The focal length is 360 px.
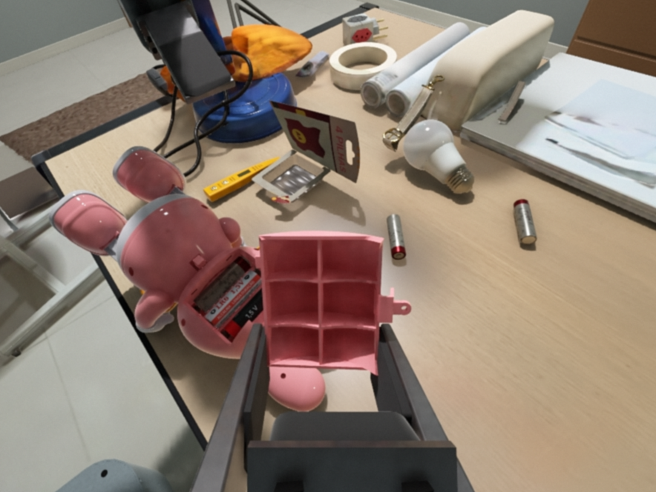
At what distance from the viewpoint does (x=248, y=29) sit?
1.761 feet

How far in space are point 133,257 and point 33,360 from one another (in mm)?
1255

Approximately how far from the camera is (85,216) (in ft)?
0.87

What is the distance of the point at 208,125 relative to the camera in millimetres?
491

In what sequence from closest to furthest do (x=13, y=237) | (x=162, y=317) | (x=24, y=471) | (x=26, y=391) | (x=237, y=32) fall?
(x=162, y=317) < (x=237, y=32) < (x=24, y=471) < (x=26, y=391) < (x=13, y=237)

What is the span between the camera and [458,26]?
0.58 meters

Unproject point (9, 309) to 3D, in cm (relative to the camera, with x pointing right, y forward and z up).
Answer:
(-117.2, 125.6, -23.2)

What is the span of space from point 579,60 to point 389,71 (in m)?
0.26

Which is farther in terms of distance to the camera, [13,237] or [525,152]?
[13,237]

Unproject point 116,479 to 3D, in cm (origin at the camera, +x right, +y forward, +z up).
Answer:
(-37.1, 60.0, -41.1)

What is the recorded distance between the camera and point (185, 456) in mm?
928

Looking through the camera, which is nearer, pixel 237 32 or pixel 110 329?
pixel 237 32

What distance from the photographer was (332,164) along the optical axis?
413 millimetres

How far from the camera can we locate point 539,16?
50.1 cm

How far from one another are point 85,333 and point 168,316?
1.12m

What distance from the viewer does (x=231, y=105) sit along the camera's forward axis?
1.620ft

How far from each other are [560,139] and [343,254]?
0.40 metres
